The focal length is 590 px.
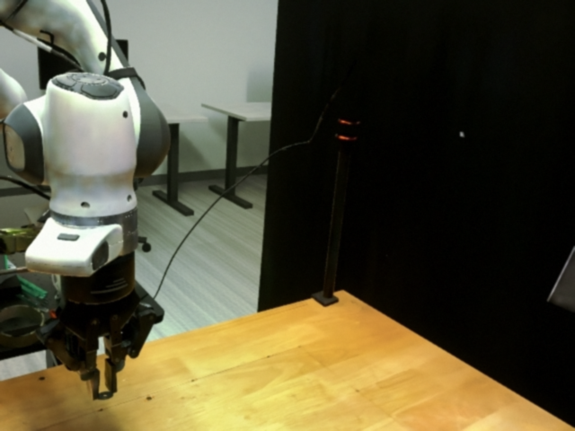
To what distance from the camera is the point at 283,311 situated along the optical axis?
3.873ft

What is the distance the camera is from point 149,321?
26.91 inches

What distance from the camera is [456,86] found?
41.43 inches

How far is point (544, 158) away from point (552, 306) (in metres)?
0.241

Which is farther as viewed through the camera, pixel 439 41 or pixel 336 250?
pixel 336 250

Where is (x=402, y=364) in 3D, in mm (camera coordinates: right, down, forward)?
(199, 259, 1026)

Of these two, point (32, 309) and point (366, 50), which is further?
point (366, 50)

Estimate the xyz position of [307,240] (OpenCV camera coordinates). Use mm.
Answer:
(49, 60, 1425)

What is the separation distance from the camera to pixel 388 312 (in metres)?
1.268

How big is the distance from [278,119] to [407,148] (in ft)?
1.228

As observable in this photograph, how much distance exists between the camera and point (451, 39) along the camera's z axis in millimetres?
1051

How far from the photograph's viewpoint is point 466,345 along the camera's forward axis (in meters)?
1.106

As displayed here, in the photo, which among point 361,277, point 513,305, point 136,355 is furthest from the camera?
point 361,277

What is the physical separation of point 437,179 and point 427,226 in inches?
3.87

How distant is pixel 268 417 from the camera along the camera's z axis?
86.1 cm

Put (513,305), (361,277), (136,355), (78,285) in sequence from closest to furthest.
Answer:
(78,285) → (136,355) → (513,305) → (361,277)

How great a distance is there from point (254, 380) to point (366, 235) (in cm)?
46.1

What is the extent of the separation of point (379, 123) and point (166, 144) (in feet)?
1.995

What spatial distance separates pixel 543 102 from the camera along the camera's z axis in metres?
0.925

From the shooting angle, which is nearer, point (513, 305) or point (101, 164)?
point (101, 164)

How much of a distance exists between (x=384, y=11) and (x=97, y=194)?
2.596 feet

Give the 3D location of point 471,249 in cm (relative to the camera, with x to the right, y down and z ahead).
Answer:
(33.3, 6.1, 106.7)

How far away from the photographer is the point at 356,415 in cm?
88.0
